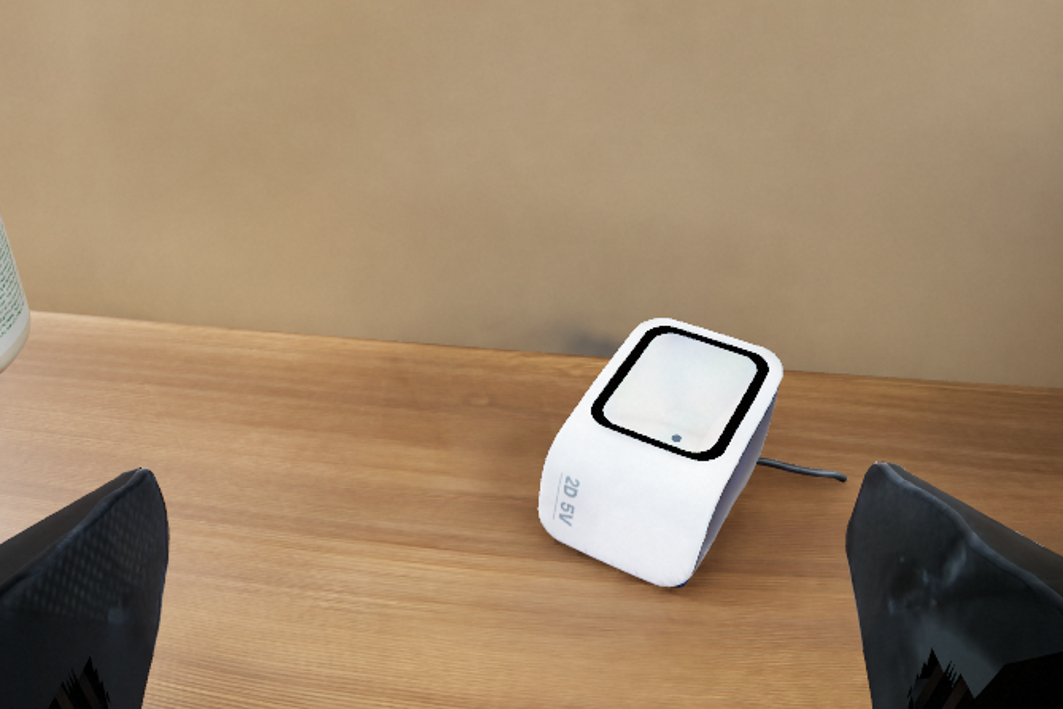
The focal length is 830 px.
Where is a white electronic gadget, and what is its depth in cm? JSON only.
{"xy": [663, 485], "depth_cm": 37.5}
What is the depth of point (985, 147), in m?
0.514
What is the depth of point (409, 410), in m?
0.534
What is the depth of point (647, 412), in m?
0.440
